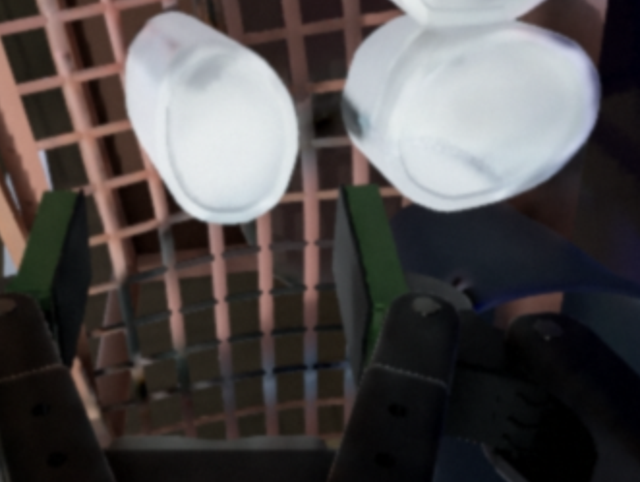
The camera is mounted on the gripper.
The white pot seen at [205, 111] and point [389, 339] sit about 10.5 cm from each other.
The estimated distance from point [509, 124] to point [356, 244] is 9.9 cm.
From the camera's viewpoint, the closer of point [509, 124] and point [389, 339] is point [389, 339].
